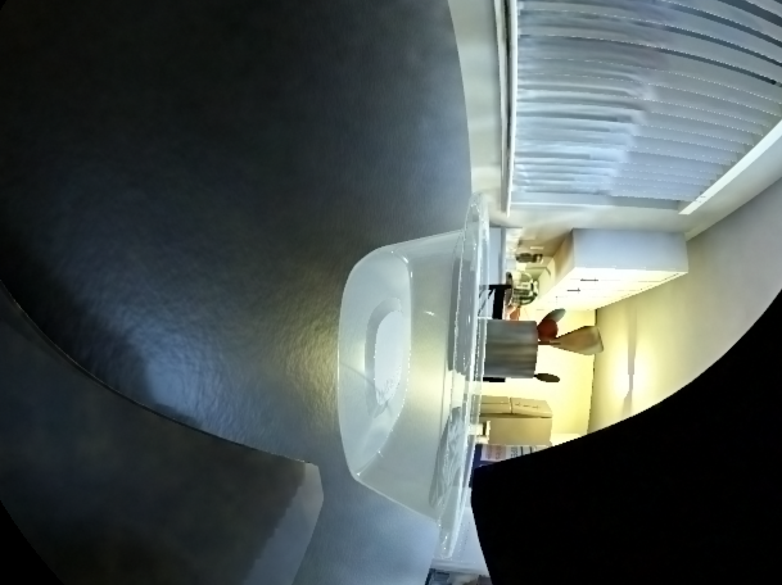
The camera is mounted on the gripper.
The spot at [249, 58] is on the left or the right of the end effector? Left
Estimate how much forward motion is left before the fingertips draw level with the clear lunchbox at [392, 298]. 2.1 in
What move in the plane at right angles to the fingers makes the tool tip face the clear lunchbox at [392, 298] head-on? 0.1 in left, 1.4 in up
In which direction and by how much should the end effector translate sideways to align with the spot at [344, 507]? 1.1 in left
